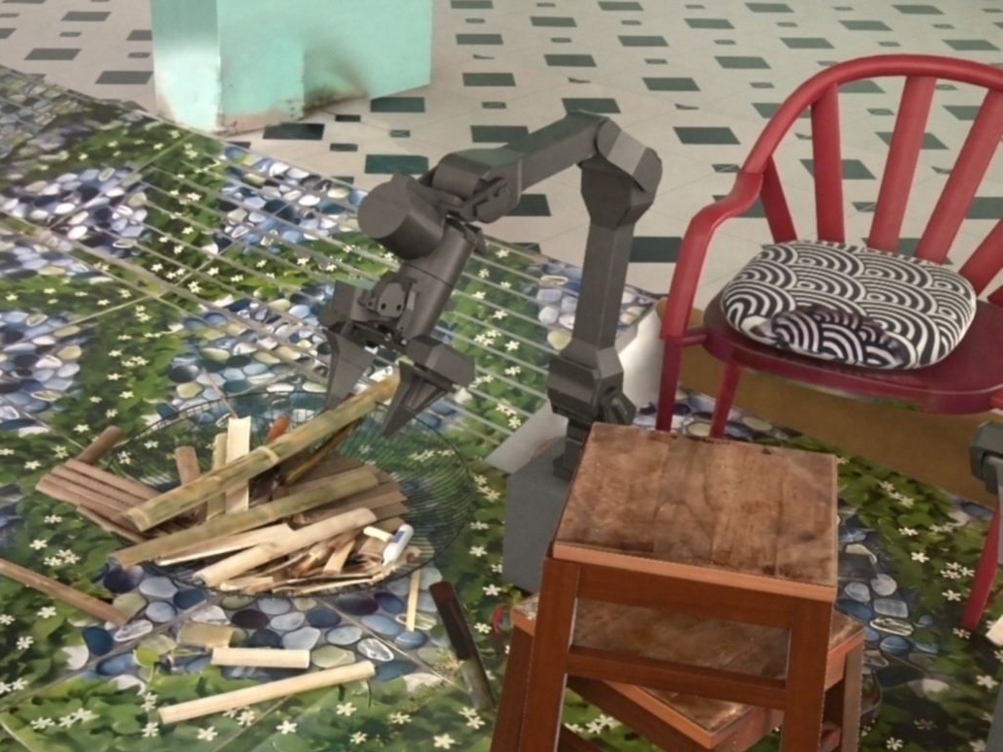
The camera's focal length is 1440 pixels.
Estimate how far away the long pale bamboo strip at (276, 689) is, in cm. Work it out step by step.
Physical size ~ 24.2 cm
Edge pixels: (161, 716), (373, 667)
Apparent size = sqrt((373 - 161)**2 + (716 - 667)**2) = 218 px
Depth = focal length * physical size / apparent size = 1440 * 24.2 / 218 = 159.9 cm
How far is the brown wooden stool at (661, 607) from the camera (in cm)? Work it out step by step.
Physical size ~ 23.2 cm
Edge pixels: (539, 592), (830, 629)
Apparent size = sqrt((830 - 539)**2 + (629 - 592)**2) = 293 px
Depth = focal length * physical size / apparent size = 1440 * 23.2 / 293 = 114.0 cm
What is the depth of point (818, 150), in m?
1.88
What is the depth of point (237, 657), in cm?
163.4
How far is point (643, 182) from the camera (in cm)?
153.8
